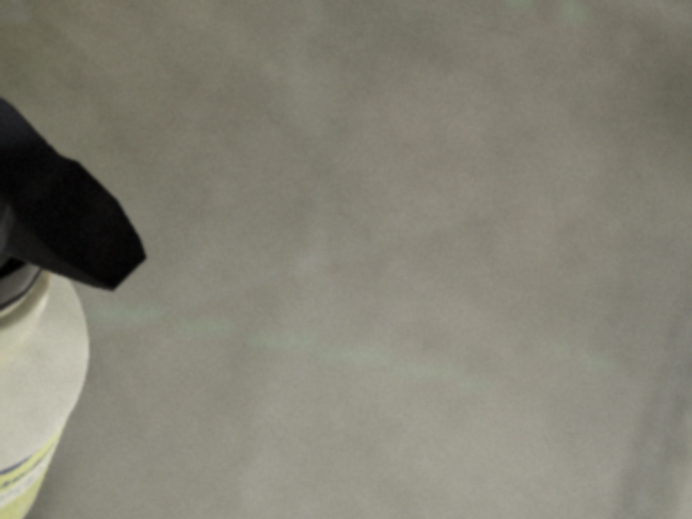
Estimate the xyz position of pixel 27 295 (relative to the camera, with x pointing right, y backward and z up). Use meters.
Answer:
(-0.069, -0.350, -0.008)

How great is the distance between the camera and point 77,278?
0.29 meters

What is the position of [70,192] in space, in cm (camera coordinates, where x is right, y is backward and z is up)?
(-5.0, -29.3, 1.2)

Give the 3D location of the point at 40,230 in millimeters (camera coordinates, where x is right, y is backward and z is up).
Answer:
(-55, -289, 5)

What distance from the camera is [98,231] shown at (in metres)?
0.29

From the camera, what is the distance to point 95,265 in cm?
29.2

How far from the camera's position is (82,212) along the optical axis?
11.54 inches

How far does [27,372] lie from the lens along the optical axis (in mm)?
388

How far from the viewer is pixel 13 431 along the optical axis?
39.2 centimetres

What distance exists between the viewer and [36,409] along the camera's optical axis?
394 millimetres

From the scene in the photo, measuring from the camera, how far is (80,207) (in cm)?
29.3

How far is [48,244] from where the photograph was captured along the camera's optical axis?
0.950 feet
